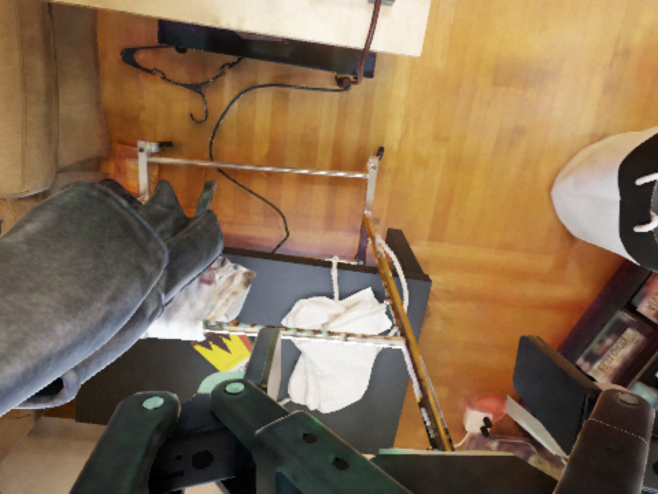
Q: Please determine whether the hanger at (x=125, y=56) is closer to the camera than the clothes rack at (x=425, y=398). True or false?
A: False
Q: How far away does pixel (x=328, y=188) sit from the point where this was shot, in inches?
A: 57.0 inches
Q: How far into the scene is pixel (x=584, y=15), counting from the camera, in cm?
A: 128.3 centimeters
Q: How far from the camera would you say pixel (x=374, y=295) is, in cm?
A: 107.7 centimeters
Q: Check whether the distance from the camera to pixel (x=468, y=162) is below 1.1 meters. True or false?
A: False
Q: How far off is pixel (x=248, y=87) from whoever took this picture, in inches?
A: 52.9 inches
